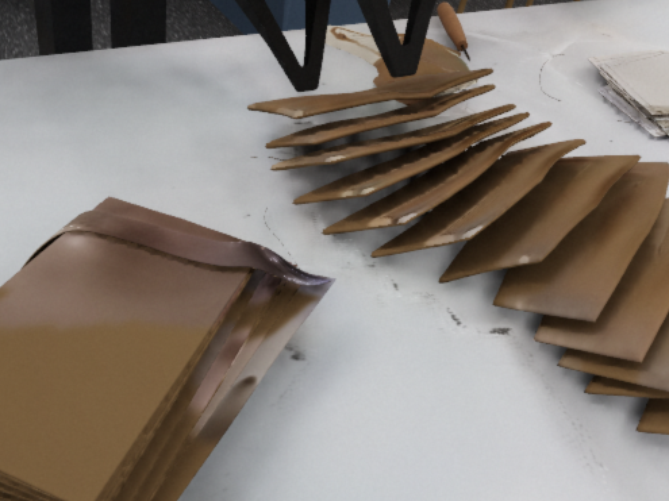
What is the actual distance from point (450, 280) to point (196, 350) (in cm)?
16.3

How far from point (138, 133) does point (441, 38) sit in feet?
0.923

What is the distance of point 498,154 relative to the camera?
39.2 cm

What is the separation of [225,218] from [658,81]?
37.5 cm

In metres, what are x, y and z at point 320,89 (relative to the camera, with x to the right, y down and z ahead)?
(-0.009, -0.109, 0.519)

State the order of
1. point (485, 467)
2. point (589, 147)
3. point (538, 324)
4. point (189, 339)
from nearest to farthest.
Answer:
point (189, 339) < point (485, 467) < point (538, 324) < point (589, 147)

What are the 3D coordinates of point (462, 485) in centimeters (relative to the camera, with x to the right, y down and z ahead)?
(5.0, 9.2, 29.8)

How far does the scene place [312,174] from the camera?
17.40 inches

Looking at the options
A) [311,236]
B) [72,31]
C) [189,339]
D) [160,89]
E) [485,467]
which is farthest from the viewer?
[72,31]

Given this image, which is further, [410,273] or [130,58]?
[130,58]

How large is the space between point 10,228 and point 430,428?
21.8 centimetres

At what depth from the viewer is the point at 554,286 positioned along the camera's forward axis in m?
0.360

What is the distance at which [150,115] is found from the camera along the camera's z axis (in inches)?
18.20

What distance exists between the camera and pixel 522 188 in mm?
371

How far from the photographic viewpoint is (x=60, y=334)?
0.254 m

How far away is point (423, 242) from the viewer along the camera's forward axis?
1.212 ft

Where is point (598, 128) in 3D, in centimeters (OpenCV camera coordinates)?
(18.9, -8.7, 54.1)

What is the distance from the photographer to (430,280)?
38.7 centimetres

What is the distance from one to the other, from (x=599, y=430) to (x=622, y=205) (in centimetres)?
12.7

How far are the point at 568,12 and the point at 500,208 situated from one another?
425mm

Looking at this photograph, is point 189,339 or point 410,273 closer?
point 189,339

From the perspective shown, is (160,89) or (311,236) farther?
(160,89)

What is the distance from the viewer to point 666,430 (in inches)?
12.50
